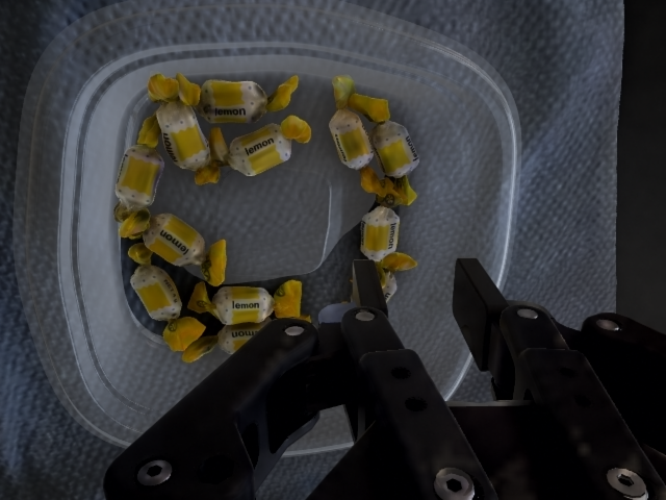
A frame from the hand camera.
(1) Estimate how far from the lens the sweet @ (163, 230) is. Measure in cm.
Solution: 20.1cm
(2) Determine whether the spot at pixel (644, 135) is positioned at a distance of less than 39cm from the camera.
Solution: yep
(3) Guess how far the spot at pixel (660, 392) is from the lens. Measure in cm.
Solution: 11.5cm
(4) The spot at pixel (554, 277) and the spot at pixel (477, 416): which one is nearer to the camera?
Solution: the spot at pixel (477, 416)
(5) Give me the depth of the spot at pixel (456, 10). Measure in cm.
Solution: 20.7cm
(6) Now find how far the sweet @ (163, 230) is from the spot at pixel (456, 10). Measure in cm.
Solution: 15.3cm
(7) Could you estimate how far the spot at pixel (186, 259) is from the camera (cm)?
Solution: 20.9cm
